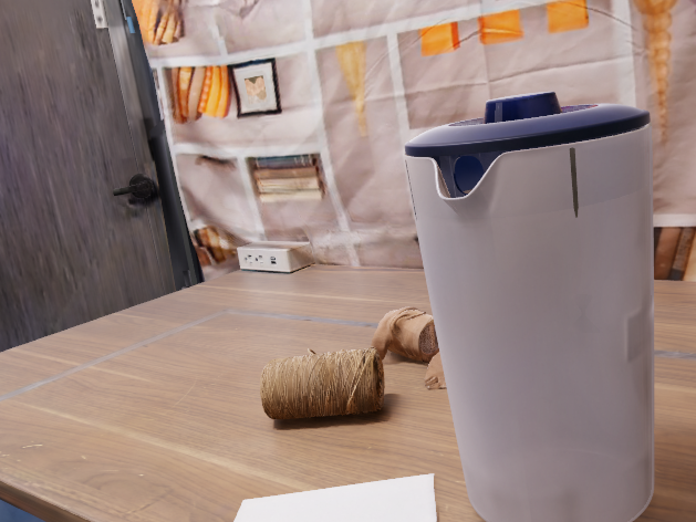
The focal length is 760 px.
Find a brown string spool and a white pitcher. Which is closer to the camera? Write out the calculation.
Brown string spool: at (307, 392), depth ≈ 71.9 cm
White pitcher: at (561, 389), depth ≈ 45.9 cm
Comparison: 45.9 < 71.9
Closer to the camera: white pitcher
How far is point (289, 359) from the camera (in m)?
0.748
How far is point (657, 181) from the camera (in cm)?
101.7
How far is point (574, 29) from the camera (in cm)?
102.0
